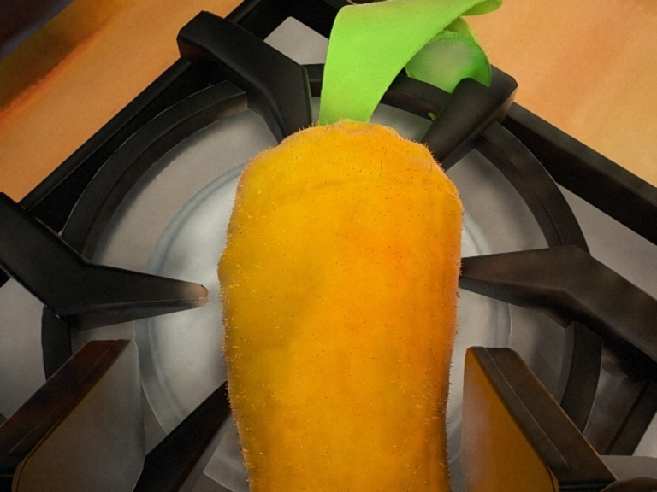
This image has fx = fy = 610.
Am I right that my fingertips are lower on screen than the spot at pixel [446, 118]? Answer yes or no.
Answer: yes
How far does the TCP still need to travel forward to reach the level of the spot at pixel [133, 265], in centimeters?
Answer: about 4.9 centimeters
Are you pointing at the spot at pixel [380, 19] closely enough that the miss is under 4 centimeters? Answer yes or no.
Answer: no
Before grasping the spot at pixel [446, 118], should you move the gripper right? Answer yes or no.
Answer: yes
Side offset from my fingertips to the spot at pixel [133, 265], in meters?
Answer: left: 0.042 meters
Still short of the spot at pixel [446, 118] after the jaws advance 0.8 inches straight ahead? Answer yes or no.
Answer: yes
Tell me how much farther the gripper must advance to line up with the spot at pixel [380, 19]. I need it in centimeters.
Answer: about 3.7 centimeters
